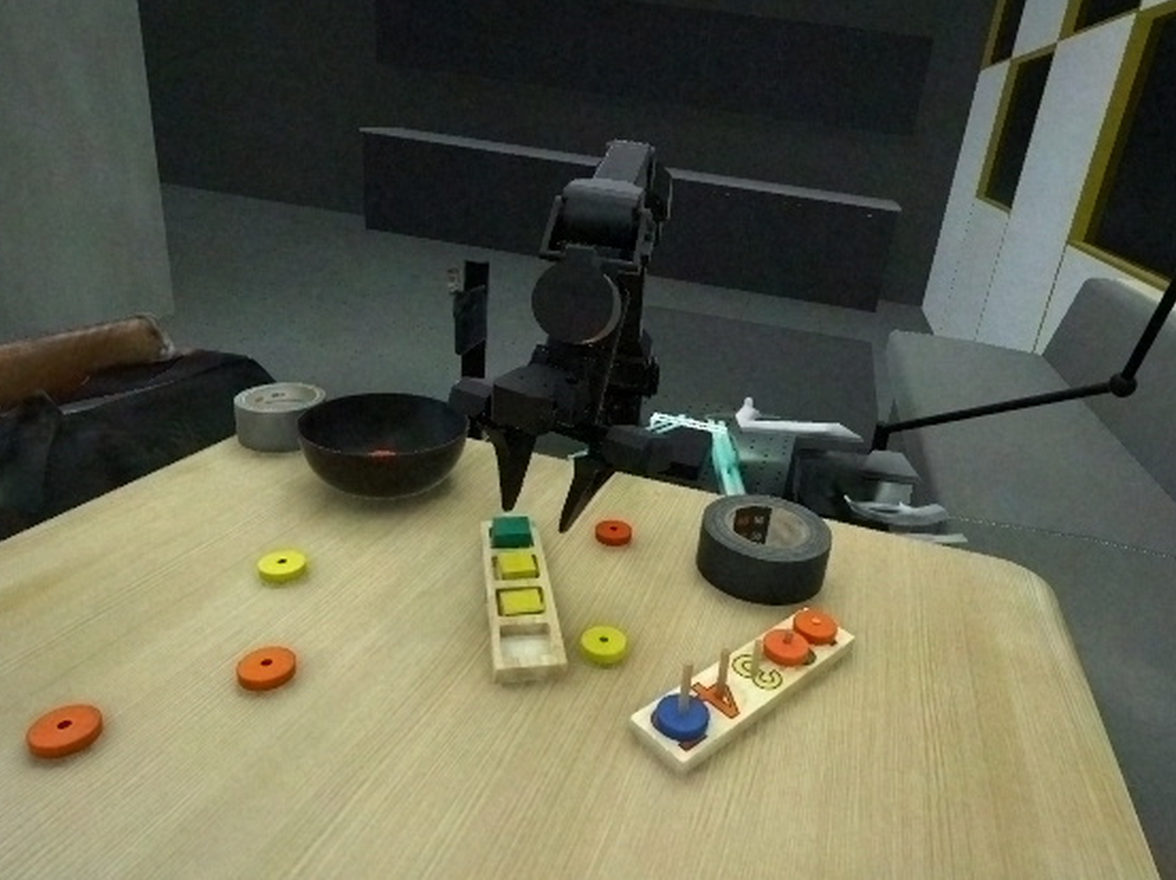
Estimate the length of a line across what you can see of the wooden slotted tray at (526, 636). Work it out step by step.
Actual span ≈ 5.3 cm
Edges: (487, 602), (552, 597)
Span in pixels = √((552 − 487)² + (602 − 597)²) = 65 px
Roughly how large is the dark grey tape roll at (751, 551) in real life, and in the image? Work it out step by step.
Actual span ≈ 11.9 cm
Edges: (700, 537), (826, 562)
Span in pixels = √((826 − 700)² + (562 − 537)²) = 128 px
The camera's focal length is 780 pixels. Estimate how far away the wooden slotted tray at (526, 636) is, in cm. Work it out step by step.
Distance from the camera = focal length × actual span / span in pixels = 780 × 5.3 / 65 = 63.6 cm
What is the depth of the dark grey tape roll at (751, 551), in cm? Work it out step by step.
Distance from the camera = focal length × actual span / span in pixels = 780 × 11.9 / 128 = 72.5 cm
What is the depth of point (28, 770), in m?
0.46
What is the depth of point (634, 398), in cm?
108.1
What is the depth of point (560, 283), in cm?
53.7
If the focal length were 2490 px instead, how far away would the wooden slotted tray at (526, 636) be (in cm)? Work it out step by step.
Distance from the camera = focal length × actual span / span in pixels = 2490 × 5.3 / 65 = 203.0 cm
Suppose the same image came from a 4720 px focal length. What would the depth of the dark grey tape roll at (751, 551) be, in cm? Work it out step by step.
Distance from the camera = focal length × actual span / span in pixels = 4720 × 11.9 / 128 = 438.8 cm
